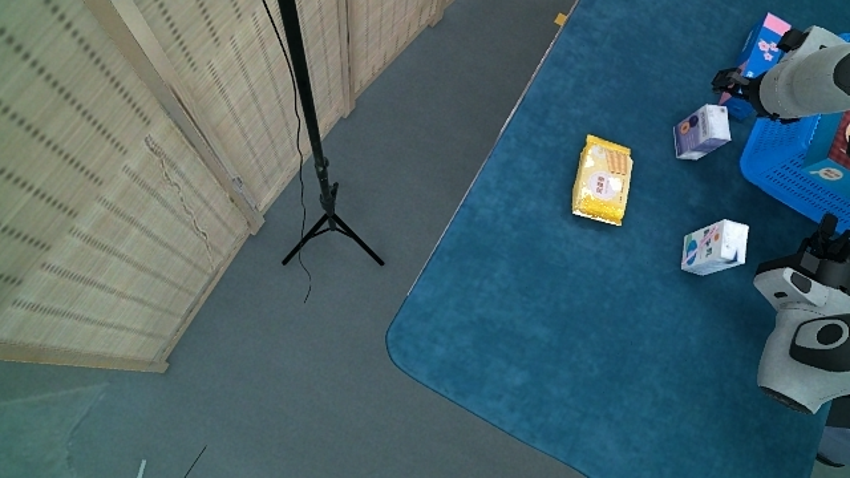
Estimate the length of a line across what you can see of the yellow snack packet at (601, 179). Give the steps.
Actual span ≈ 9.1 cm
Endpoints: (576, 174), (629, 185)
Apparent span = √((629 - 576)² + (185 - 174)²) = 54 px
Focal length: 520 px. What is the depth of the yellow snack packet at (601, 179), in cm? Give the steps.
Depth = focal length × actual span / apparent span = 520 × 9.1 / 54 = 87.6 cm
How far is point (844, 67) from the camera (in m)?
0.631
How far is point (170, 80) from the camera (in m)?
0.823
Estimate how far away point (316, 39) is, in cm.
119.5
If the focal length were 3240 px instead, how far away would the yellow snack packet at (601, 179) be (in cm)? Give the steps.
Depth = focal length × actual span / apparent span = 3240 × 9.1 / 54 = 546.0 cm
